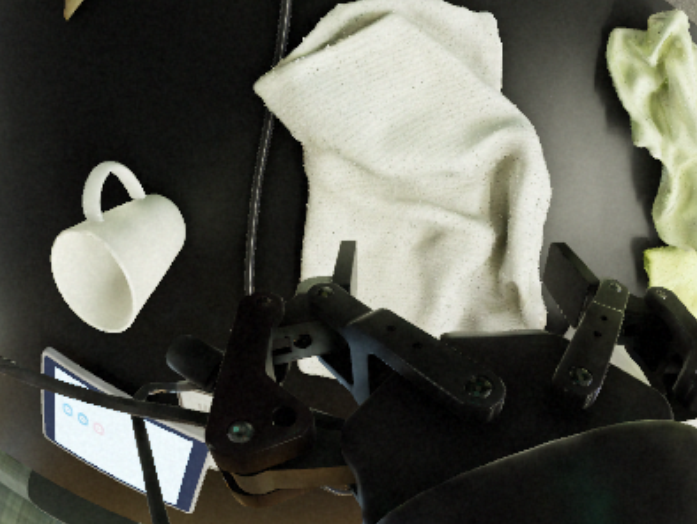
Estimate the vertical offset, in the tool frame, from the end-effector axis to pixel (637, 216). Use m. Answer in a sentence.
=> The TCP, moving up or down in the gripper's own frame to center on pixel (637, 216), needs to go 0.036 m down.
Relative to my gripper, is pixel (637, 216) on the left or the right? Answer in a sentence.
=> Measured against the claw, pixel (637, 216) lies right.
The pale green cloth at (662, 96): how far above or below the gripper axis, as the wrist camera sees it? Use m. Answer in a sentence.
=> In the gripper frame, the vertical correction needed to align with the pale green cloth at (662, 96) is 0.084 m up.
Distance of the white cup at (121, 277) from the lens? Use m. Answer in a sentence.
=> The distance between the lens and the white cup at (121, 277) is 0.259 m.
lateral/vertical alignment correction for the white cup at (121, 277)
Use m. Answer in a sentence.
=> To line the gripper up with the white cup at (121, 277), it should move 0.258 m to the left and 0.061 m down.
